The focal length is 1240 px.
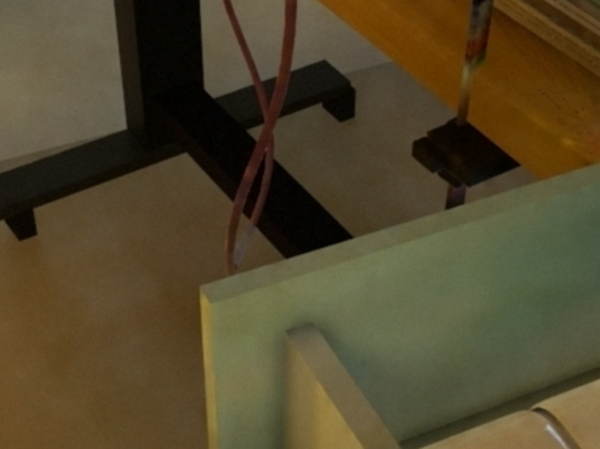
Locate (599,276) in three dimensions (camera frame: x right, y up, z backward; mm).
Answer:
(135, -23, -558)

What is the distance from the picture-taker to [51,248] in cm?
178.6

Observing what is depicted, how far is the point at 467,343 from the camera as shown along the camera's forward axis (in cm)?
54.3

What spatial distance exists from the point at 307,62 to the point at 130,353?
751 mm

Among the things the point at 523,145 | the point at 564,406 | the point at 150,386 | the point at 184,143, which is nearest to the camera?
the point at 564,406

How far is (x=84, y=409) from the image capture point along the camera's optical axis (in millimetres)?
1550

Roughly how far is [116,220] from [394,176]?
0.432m

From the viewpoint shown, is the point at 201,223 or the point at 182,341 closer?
the point at 182,341

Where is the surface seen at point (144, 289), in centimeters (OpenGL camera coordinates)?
(-21.5, -9.1, -172.1)

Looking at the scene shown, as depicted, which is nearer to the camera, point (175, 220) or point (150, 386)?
point (150, 386)

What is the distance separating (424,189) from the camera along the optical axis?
190.2cm

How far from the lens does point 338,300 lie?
48.8cm

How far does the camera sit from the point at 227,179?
1667 mm

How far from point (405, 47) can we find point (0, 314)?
1106mm

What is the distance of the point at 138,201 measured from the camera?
187.2 centimetres

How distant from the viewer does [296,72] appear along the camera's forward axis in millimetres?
2016

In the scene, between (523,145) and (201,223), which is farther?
(201,223)

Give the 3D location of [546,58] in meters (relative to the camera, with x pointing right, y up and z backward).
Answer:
(0.131, 0.088, -0.664)

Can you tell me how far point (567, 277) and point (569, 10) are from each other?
0.567ft

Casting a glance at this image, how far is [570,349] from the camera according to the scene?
1.911ft

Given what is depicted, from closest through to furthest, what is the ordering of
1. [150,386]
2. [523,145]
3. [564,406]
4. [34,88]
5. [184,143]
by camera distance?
[564,406]
[523,145]
[150,386]
[184,143]
[34,88]

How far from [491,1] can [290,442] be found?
0.829ft

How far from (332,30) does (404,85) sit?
213 millimetres
